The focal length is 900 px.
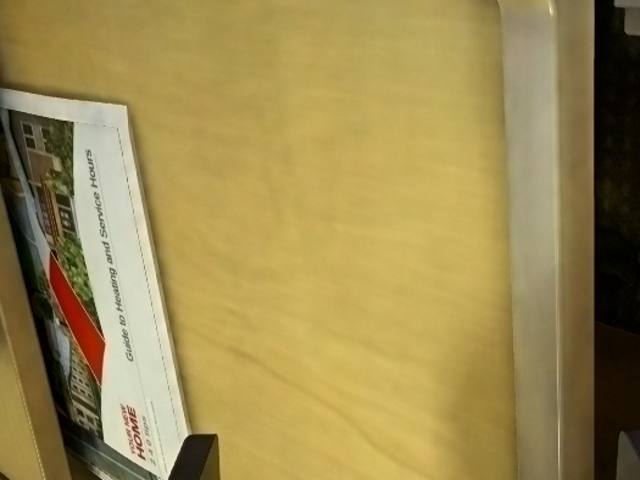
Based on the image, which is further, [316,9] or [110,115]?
[110,115]

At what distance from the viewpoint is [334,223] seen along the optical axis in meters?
0.350

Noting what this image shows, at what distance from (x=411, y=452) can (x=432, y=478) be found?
13mm

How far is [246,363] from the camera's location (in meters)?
0.435

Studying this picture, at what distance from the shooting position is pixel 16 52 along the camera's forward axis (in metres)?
0.509

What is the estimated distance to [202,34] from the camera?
373mm

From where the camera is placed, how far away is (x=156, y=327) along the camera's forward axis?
482 mm

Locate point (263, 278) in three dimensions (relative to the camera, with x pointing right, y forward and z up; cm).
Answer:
(-2.5, 40.0, -1.7)

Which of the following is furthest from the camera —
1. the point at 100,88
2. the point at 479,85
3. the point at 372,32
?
the point at 100,88

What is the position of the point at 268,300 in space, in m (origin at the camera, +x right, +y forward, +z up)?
(-0.023, 0.403, -0.027)

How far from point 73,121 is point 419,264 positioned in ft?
0.768

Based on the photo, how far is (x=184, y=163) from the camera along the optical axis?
417 mm

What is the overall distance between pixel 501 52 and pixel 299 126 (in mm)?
104

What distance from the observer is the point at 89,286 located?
1.705ft

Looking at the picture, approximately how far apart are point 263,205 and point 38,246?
0.228m

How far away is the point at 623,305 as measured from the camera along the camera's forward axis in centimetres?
109.9

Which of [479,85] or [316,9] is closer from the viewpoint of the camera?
[479,85]

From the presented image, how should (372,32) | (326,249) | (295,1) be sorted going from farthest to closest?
(326,249), (295,1), (372,32)

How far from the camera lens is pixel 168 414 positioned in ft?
1.657

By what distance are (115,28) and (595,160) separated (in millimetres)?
768

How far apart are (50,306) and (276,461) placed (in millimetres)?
205

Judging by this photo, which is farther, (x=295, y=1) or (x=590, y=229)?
(x=295, y=1)

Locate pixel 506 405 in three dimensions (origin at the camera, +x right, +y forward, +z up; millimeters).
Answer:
(66, 312, -58)
